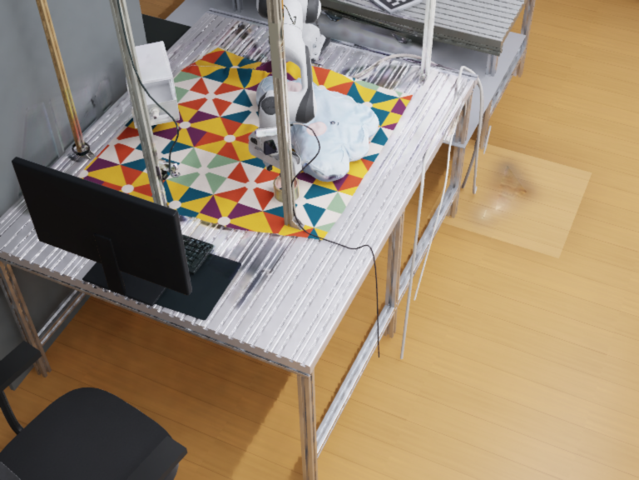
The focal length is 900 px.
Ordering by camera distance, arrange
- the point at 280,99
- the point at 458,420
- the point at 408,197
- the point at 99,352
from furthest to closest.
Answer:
the point at 99,352 > the point at 458,420 > the point at 408,197 > the point at 280,99

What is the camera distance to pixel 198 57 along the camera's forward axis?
363.1 cm

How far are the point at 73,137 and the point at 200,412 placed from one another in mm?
1104

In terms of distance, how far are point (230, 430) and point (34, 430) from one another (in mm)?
777

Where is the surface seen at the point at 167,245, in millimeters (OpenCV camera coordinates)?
(-419, 15, 2481)

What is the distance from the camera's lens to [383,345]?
355.0 centimetres

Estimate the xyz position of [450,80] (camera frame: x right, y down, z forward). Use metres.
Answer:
(0.510, -0.620, 3.499)

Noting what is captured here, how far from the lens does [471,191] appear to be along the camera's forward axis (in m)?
4.152

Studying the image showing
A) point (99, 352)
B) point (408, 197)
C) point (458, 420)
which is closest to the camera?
point (408, 197)

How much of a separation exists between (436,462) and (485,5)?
2.064 m

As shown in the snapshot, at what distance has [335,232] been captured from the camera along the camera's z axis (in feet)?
9.644

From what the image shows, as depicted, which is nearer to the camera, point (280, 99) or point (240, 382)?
point (280, 99)

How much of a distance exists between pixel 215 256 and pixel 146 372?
2.736 ft

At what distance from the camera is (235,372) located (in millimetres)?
3470

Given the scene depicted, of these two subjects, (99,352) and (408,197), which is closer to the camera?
(408,197)

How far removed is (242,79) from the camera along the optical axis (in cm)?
351.4

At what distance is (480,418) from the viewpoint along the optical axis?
331.0 cm

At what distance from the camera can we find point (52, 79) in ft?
10.147

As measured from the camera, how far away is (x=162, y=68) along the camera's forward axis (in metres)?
3.247

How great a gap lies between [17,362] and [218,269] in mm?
656

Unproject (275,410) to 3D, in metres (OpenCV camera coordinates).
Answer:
(-0.163, 0.634, 3.350)

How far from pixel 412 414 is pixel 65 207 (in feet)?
4.925

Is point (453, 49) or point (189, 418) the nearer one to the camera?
point (189, 418)
